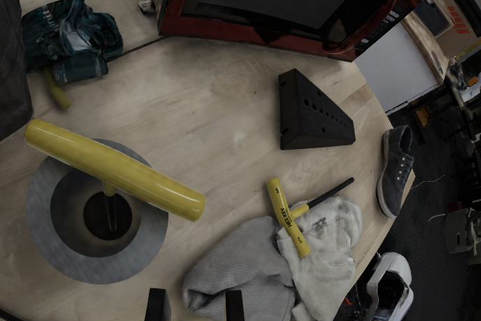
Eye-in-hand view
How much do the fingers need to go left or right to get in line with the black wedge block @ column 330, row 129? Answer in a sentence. The horizontal offset in the image from the tool tip to the black wedge block @ column 330, row 129 is 8.8 inches right.
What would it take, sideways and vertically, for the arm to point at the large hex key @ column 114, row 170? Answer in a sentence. The lateral and vertical move bringing the gripper in line with the large hex key @ column 114, row 170 is 1.9 inches left and 1.4 inches up.
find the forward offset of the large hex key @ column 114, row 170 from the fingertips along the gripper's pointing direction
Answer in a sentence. Ignoring sideways offset, the large hex key @ column 114, row 170 is ahead of the fingertips along the tool axis by 2.2 inches.
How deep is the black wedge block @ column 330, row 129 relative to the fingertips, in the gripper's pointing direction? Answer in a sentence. Looking down the gripper's axis, the fingertips are behind the black wedge block @ column 330, row 129 by 13.3 inches.
